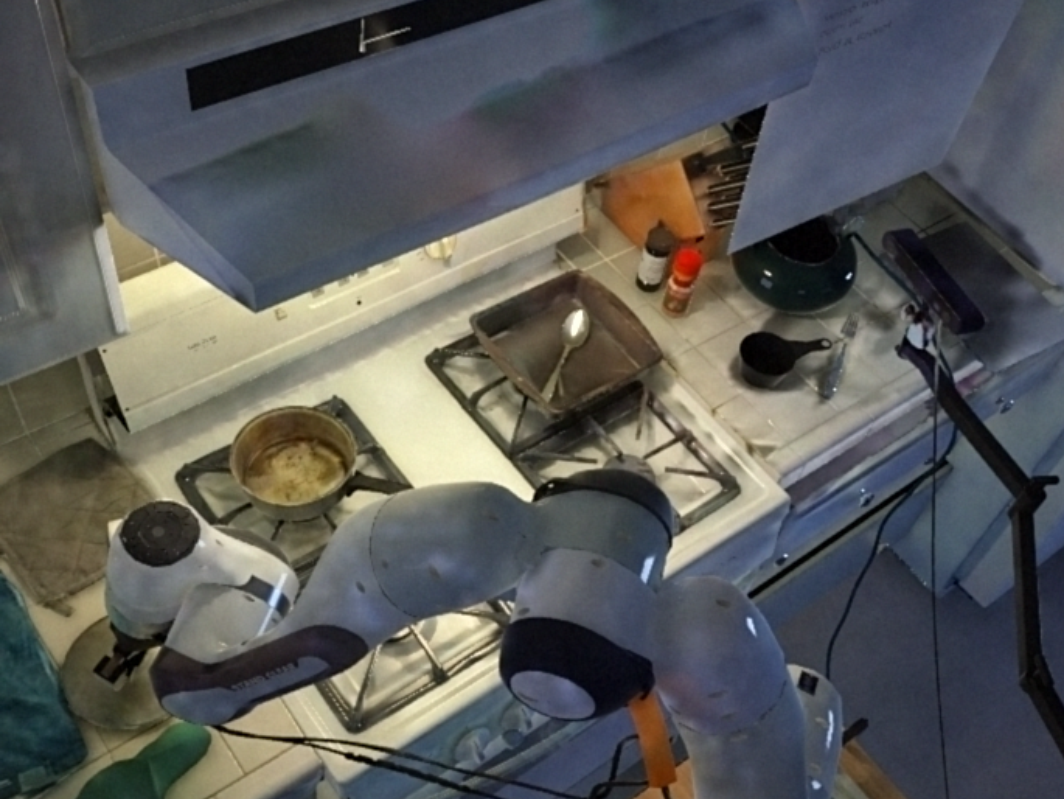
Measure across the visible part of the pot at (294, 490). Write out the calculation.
Real size: about 15.1 cm
Edge pixels: (301, 405), (331, 508)
Size in pixels = sqrt((331 - 301)^2 + (508 - 405)^2) = 107 px
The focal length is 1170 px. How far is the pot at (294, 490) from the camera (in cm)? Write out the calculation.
Depth = focal length * real size / size in pixels = 1170 * 15.1 / 107 = 165.1 cm
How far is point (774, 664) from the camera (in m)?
0.962
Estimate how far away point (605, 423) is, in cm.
176.0
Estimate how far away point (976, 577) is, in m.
2.632
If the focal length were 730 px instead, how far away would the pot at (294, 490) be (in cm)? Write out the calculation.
Depth = focal length * real size / size in pixels = 730 * 15.1 / 107 = 103.0 cm
